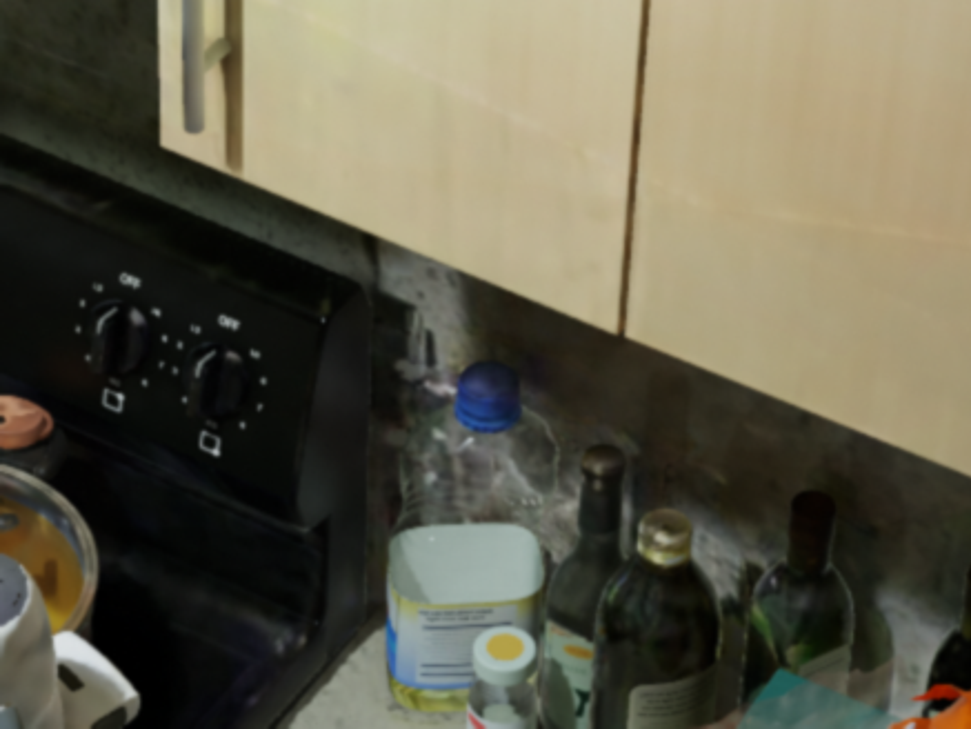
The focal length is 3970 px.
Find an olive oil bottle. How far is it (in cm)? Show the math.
Location: (676, 652)
Opposite edges: (593, 638), (719, 648)
Size in pixels = sqrt((719 - 593)^2 + (648 - 638)^2) = 126 px
Actual size ≈ 8.2 cm
Distance from the camera = focal length * actual size / size in pixels = 3970 * 8.2 / 126 = 258.4 cm
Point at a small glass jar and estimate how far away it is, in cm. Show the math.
Location: (489, 690)
Opposite edges: (473, 677), (535, 677)
Size in pixels = 535 - 473 = 62 px
Actual size ≈ 4.1 cm
Distance from the camera = focal length * actual size / size in pixels = 3970 * 4.1 / 62 = 262.5 cm
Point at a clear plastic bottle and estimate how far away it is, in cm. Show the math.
Location: (472, 536)
Opposite edges: (391, 529), (542, 545)
Size in pixels = sqrt((542 - 391)^2 + (545 - 529)^2) = 152 px
Actual size ≈ 10.4 cm
Distance from the camera = focal length * actual size / size in pixels = 3970 * 10.4 / 152 = 271.6 cm
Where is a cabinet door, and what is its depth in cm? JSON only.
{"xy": [327, 10], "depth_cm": 212.3}
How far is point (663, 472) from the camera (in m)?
2.628
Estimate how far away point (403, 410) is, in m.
2.718
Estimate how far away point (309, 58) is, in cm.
214.9
